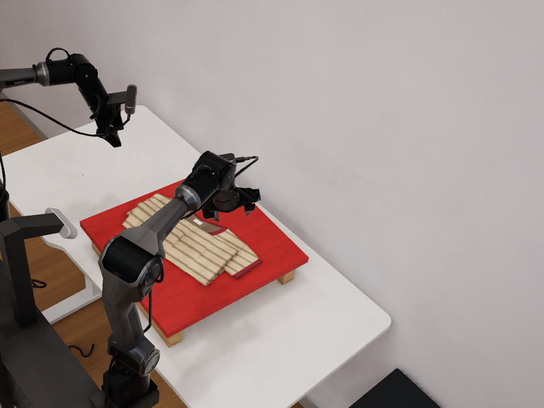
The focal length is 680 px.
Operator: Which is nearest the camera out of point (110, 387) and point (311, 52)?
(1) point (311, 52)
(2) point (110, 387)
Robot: 2
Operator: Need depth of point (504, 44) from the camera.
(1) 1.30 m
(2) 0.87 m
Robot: 1
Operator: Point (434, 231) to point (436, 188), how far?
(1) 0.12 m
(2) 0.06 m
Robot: 1
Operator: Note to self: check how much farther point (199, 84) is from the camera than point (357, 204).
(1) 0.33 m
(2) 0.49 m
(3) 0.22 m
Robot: 1
